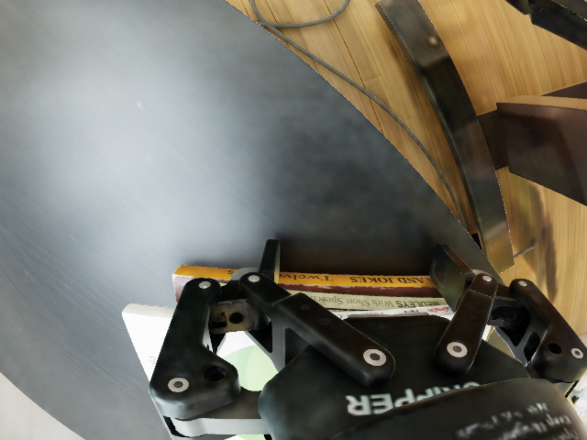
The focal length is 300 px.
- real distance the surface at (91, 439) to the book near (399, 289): 47.9 centimetres
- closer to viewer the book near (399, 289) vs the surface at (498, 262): the book near (399, 289)
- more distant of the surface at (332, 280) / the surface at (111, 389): the surface at (111, 389)
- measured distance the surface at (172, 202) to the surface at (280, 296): 8.8 centimetres
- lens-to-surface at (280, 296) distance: 10.2 centimetres
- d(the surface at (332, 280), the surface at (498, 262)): 63.0 centimetres
